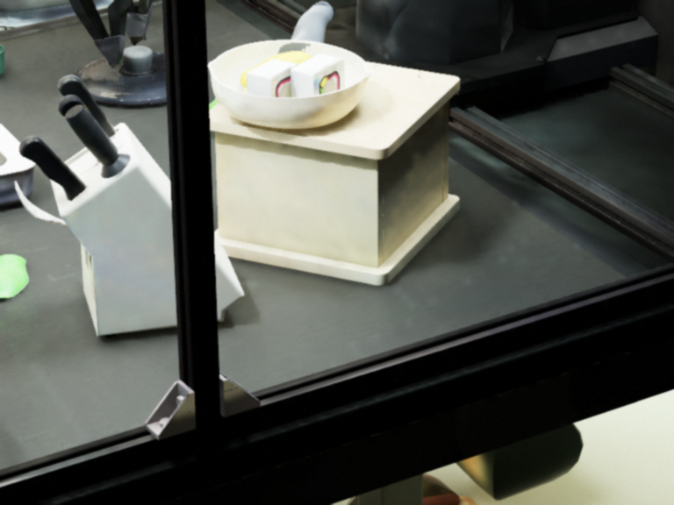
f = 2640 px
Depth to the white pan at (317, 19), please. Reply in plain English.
I'd estimate 2.02 m.
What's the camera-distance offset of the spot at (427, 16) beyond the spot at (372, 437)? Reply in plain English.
0.35 m more distance.
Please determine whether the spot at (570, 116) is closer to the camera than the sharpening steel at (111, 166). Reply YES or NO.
NO
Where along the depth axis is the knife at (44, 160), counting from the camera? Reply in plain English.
Somewhere near 1.80 m.
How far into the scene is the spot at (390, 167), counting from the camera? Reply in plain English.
The spot at (390, 167) sits about 1.92 m away.
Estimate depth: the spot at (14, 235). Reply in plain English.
I'd estimate 2.02 m.
